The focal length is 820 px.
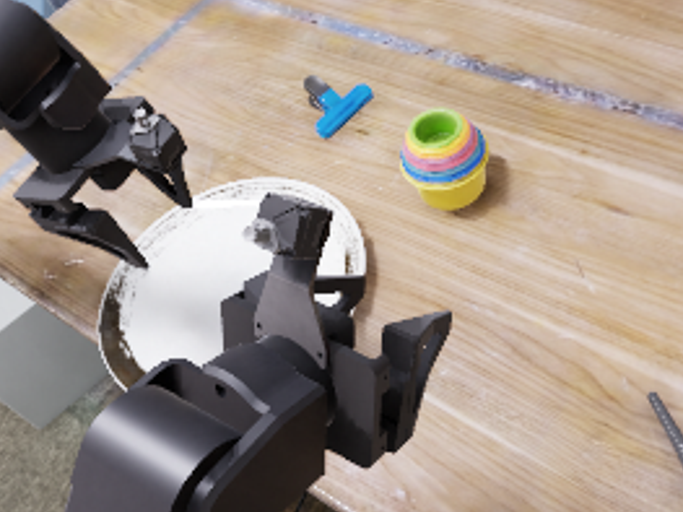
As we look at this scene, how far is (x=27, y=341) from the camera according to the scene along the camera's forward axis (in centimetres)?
173.3

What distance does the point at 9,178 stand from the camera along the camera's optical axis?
1.004m

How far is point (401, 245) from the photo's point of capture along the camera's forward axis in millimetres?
771

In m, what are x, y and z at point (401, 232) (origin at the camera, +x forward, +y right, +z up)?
(0.781, 0.059, 0.023)

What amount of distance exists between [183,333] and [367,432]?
406 millimetres

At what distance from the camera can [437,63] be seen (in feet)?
2.995

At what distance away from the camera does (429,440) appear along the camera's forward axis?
0.644 metres

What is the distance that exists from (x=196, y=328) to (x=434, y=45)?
0.423m

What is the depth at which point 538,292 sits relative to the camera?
2.282 ft

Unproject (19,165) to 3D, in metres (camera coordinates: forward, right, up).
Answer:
(1.014, -0.380, 0.109)

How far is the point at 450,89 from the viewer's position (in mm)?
881

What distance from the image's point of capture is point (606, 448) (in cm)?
59.7

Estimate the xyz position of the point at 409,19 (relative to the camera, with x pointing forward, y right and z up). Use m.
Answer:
(0.975, 0.084, 0.283)

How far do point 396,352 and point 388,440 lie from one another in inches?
1.92

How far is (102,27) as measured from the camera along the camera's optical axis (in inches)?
45.32
